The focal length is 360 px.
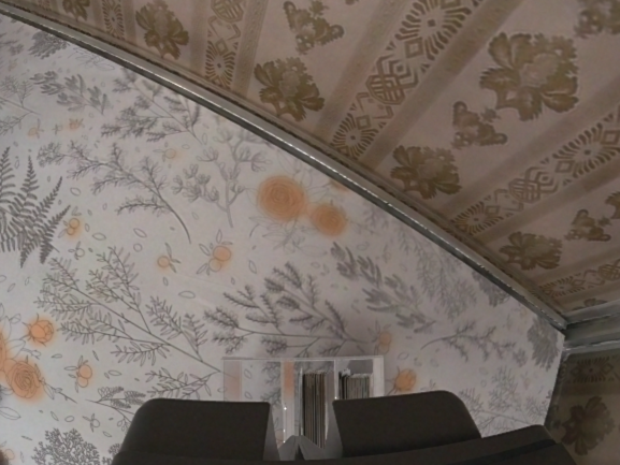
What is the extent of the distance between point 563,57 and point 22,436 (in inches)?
16.98

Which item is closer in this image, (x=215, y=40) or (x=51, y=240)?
(x=51, y=240)

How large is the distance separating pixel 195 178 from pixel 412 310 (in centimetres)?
20.2

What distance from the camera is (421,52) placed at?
210mm

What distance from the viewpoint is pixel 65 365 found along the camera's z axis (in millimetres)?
195

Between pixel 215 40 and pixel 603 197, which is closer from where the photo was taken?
pixel 603 197

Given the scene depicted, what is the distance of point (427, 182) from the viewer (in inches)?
12.29

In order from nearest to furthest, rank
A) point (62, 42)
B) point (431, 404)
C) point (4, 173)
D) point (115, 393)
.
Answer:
point (431, 404)
point (115, 393)
point (4, 173)
point (62, 42)

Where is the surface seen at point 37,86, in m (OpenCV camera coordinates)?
(-0.258, -0.144, 0.255)

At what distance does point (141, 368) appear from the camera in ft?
0.693

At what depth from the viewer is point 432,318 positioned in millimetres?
282

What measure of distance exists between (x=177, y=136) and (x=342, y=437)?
0.281m

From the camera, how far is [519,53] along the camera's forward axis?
0.174 metres

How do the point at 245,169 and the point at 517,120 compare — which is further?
the point at 245,169

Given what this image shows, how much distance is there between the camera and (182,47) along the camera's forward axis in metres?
0.298

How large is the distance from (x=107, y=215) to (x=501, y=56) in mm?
290

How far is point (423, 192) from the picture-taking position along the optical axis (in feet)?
1.070

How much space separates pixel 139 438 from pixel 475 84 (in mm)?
251

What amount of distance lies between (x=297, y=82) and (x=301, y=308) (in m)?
0.183

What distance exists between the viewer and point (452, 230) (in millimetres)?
350

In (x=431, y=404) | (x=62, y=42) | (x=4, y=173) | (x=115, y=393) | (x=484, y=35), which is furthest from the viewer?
(x=62, y=42)

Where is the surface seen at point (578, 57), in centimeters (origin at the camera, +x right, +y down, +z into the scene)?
(15.7, -10.5, 15.3)

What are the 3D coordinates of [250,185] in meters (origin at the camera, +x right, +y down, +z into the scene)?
(-0.046, -0.037, 0.278)
